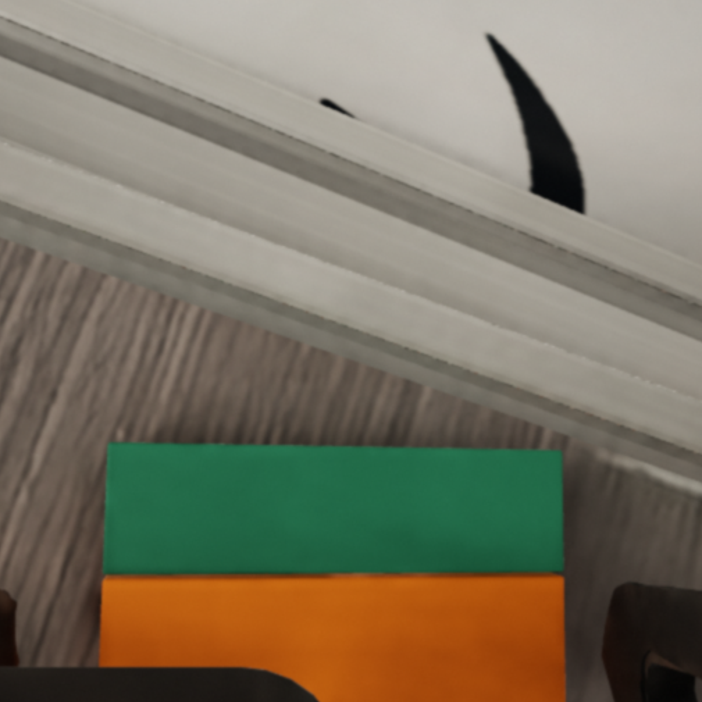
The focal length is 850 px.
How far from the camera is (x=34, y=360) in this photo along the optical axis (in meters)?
0.145

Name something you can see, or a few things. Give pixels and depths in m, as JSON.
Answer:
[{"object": "orange green block", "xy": [156, 494], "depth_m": 0.113}]

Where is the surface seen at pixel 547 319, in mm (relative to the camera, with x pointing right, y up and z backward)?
(49, 8, -215)

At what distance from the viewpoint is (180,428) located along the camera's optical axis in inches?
5.81

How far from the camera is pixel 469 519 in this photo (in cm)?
12.0

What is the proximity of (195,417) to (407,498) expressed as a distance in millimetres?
47

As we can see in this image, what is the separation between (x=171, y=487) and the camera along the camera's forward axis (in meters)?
0.113

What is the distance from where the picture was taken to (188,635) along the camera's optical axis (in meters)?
0.111

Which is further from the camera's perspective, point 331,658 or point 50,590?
point 50,590

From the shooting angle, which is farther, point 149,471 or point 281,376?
point 281,376

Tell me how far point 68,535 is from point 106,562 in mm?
35

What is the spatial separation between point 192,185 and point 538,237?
0.088 meters

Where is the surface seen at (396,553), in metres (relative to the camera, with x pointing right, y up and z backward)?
(0.006, -0.028, -0.118)

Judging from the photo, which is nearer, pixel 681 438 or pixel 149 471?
pixel 149 471

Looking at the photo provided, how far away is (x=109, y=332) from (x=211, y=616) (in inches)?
2.27

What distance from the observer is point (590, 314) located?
218mm

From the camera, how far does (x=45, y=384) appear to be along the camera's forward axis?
14.5 cm

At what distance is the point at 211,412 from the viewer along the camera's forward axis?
0.149 meters
